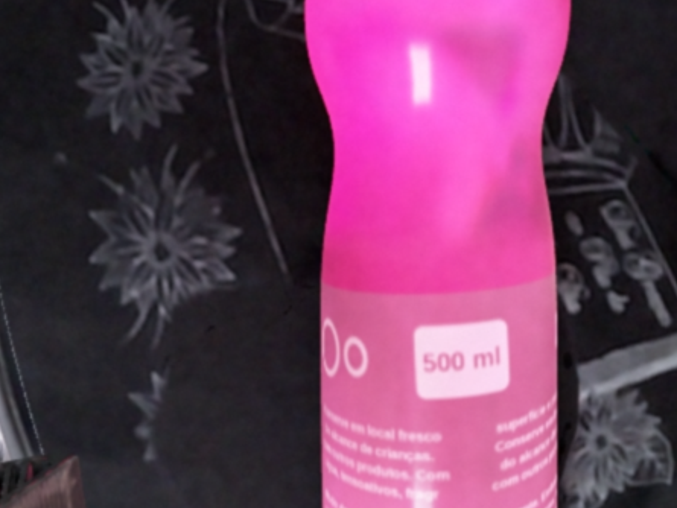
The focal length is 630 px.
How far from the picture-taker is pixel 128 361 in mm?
190

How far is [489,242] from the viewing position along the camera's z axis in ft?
0.433

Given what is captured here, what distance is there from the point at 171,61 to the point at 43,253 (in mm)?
71

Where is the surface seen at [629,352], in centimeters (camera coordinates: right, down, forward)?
(10.2, 3.7, 20.6)

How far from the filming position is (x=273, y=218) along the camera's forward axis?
19.0 centimetres

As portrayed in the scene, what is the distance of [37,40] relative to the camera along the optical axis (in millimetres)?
177

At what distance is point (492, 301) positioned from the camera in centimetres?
13.3

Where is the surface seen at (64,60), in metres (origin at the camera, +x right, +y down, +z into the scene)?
(-0.088, -0.057, 0.179)

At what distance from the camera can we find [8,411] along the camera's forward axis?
7.44 inches

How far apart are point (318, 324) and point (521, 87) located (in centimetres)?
9.7

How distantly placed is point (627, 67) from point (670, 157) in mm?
36

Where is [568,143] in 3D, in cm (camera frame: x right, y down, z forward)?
(7.6, -3.6, 19.6)

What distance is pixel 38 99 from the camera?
0.179m

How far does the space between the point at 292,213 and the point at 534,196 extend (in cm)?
7.8

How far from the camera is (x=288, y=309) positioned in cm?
19.3

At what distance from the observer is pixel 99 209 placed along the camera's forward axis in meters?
0.184
